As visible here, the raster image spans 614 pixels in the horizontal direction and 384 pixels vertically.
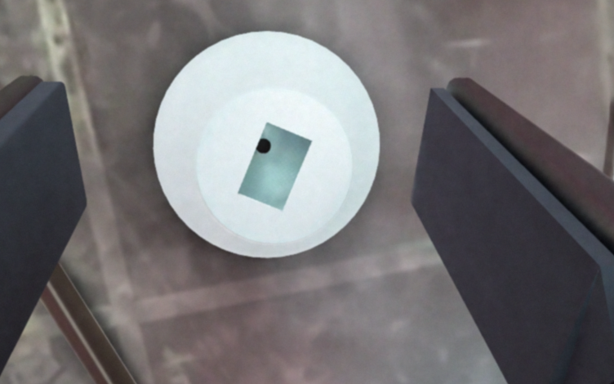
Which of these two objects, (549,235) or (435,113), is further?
(435,113)

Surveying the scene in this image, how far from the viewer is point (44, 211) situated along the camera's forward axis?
64 mm

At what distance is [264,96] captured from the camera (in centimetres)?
8.8

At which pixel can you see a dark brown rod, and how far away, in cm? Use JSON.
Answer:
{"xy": [86, 340], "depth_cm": 13.2}

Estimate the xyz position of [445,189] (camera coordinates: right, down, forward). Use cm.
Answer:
(1.9, 0.0, 7.2)

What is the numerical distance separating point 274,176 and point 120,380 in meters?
0.071

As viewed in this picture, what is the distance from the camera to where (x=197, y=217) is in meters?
0.118

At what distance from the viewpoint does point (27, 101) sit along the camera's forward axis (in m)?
0.063

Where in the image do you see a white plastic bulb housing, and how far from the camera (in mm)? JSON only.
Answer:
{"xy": [203, 192], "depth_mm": 90}

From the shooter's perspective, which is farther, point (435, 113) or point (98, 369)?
point (98, 369)

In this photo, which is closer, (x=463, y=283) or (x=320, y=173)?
(x=463, y=283)

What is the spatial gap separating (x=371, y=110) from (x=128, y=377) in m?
0.099

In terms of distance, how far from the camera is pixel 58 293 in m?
0.129

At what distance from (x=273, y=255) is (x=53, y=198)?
7.1 centimetres

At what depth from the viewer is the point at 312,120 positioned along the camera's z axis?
0.295ft

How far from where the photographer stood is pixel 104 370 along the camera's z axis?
0.134 meters

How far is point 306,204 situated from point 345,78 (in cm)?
4.1

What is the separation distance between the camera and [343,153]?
9.1 cm

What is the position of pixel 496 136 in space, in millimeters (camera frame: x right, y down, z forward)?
(23, -7, 64)
